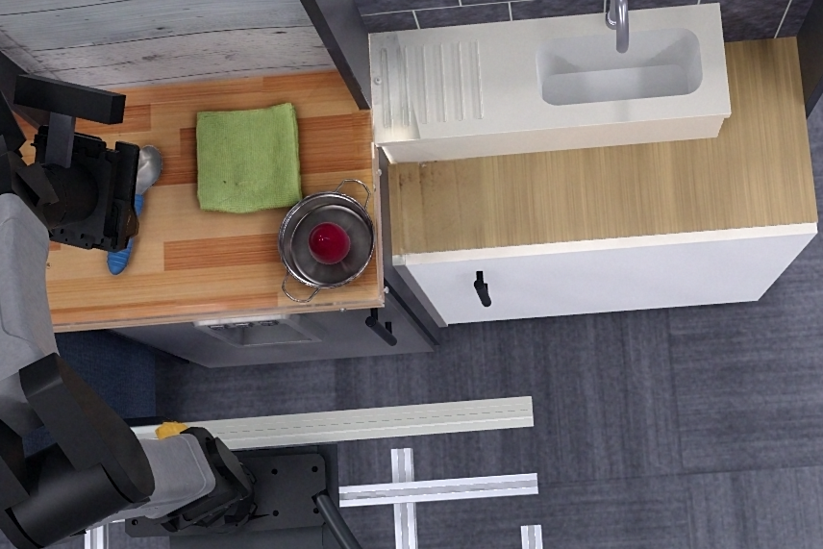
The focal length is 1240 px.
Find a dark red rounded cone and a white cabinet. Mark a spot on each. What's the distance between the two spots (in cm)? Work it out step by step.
Dark red rounded cone: pixel (323, 246), depth ≈ 122.3 cm
White cabinet: pixel (496, 291), depth ≈ 158.2 cm
Gap in the image plane ≈ 17.9 cm
Depth gap = 158.2 - 122.3 = 35.9 cm
Distance = √(gap in the image plane² + depth gap²) = √(17.9² + 35.9²) = 40.1 cm
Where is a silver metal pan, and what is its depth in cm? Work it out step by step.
Location: (295, 246)
Edge pixels: (321, 191), (331, 288)
Size in pixels = √((331 - 321)² + (288 - 191)²) = 98 px
Real size ≈ 10.0 cm
Distance from the camera = focal length × real size / size in pixels = 1240 × 10.0 / 98 = 126.5 cm
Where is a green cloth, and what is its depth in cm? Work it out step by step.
Location: (260, 167)
Edge pixels: (244, 110), (250, 212)
Size in pixels = √((250 - 244)² + (212 - 110)²) = 102 px
Real size ≈ 11.0 cm
Distance from the camera = focal length × real size / size in pixels = 1240 × 11.0 / 102 = 133.7 cm
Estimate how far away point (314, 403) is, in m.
1.842
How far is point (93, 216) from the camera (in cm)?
111.5
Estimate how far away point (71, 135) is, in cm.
107.5
